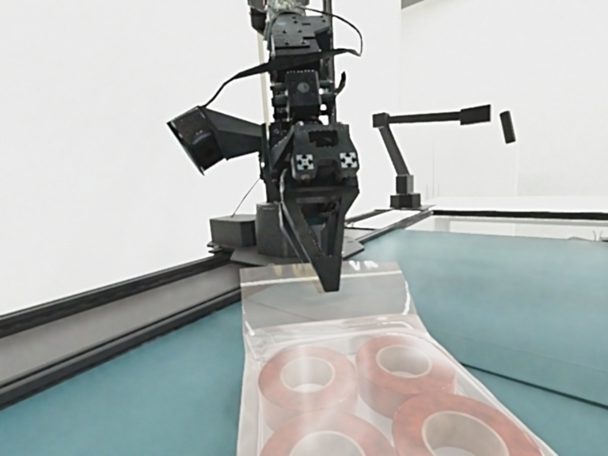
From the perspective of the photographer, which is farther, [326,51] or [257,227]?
[257,227]

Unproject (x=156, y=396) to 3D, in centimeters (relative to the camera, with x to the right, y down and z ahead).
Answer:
(-9.8, 11.2, 20.0)

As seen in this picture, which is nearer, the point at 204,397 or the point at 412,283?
the point at 204,397

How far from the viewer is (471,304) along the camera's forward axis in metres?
0.304

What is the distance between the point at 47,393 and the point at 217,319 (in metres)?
0.134

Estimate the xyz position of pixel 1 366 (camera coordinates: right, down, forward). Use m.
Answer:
(-0.260, 0.119, 0.258)

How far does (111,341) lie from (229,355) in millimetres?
105

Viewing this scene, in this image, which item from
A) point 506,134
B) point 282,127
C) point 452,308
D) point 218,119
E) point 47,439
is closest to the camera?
point 47,439

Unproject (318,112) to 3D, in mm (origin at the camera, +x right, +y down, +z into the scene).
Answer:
(13, -103, 267)

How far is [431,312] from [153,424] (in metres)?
0.244

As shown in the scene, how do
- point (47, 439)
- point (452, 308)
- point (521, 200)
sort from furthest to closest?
point (521, 200)
point (452, 308)
point (47, 439)

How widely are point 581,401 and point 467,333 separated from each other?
0.082 m

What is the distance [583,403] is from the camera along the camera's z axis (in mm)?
172

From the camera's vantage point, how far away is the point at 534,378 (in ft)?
0.635

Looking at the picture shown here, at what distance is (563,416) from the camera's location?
164 mm

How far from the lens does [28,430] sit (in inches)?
7.00

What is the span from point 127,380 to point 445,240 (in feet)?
1.797

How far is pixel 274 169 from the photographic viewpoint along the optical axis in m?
0.263

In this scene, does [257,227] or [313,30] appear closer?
[313,30]

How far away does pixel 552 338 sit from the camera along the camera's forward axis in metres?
0.237

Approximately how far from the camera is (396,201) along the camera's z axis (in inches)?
37.98

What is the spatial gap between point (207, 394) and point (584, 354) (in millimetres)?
265

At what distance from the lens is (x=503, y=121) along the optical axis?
0.836 metres
